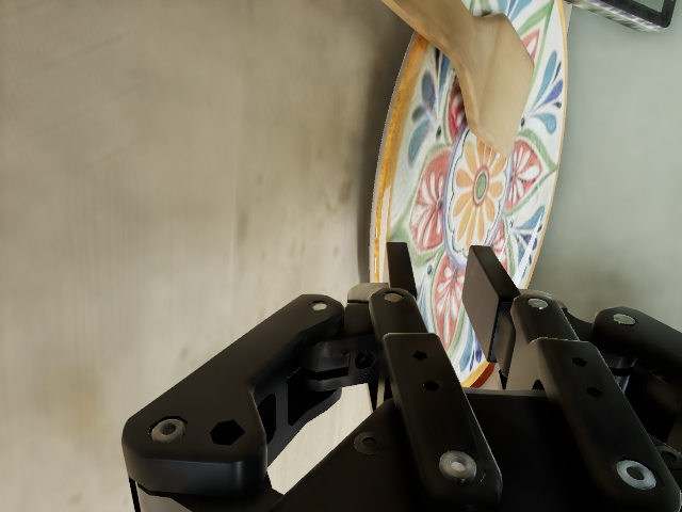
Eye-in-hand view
Does the wooden spatula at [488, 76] appear on the left or right relative to the tool tip?
right
Tell me whether point [525, 40] or point [468, 99] is closer to the end effector's fingertips.
point [468, 99]
Suppose you drive the end effector forward by 9 in. Would you still come up short of the wooden spatula? Reply YES or NO.
NO
remaining TCP advance to point [634, 147]? Give it in inches.
9.3 in
Which direction, left or right, aligns the end effector with point [634, 147]?
right
